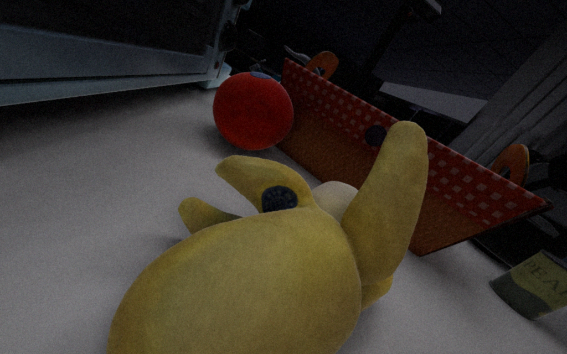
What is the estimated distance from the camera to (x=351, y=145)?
207 mm

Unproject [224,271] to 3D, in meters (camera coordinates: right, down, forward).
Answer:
(-0.013, 0.021, 0.044)

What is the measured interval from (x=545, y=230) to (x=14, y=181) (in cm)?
49.8

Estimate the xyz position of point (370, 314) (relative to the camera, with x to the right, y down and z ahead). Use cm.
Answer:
(5.1, 8.0, 11.6)

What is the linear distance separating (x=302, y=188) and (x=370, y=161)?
140 mm

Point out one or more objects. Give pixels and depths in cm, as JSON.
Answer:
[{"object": "red checkered basket", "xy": [492, 202], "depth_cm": 15.4}, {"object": "stuffed banana", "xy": [261, 302], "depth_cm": 4.3}, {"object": "red stuffed tomato", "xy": [266, 107], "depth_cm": 17.6}, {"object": "small tin can", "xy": [528, 281], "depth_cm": 20.2}]

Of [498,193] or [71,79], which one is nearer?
[71,79]

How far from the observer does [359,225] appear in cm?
7.2

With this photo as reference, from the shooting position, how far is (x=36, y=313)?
0.193 ft

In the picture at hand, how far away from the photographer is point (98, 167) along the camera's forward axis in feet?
0.36

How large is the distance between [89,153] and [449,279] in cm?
31.1

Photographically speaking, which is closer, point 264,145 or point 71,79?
point 71,79

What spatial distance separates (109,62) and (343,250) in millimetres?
163

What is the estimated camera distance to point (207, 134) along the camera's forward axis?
208 mm

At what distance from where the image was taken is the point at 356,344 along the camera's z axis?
0.10 meters

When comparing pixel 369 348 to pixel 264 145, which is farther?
pixel 264 145

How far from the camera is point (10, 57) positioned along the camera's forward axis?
0.08m

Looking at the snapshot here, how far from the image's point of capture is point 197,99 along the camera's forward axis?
0.28 m
